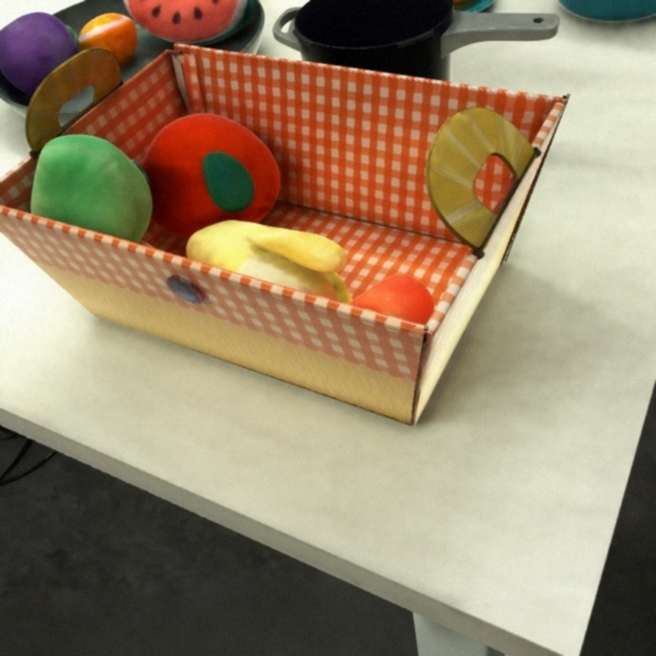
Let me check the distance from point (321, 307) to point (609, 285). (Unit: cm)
Close to 20.3 cm.

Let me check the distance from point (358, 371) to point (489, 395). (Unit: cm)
Close to 7.9 cm.

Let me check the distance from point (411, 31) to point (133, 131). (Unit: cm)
Close to 24.6 cm.

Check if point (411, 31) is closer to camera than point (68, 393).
nope

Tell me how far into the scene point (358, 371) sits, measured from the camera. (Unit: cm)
It's 33.0 cm away.

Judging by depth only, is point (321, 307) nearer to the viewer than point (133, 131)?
yep

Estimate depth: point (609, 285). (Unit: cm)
That's 40.8 cm.

